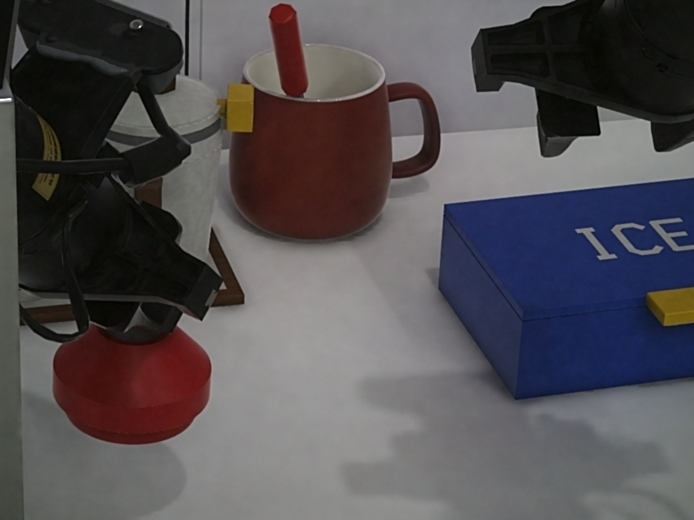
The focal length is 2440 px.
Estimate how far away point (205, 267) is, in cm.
97.3
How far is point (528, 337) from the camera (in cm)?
120.9
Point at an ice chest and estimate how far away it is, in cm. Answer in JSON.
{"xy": [548, 294], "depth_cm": 121.6}
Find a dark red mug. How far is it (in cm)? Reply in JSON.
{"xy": [341, 165], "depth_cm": 133.7}
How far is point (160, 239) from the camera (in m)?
0.985
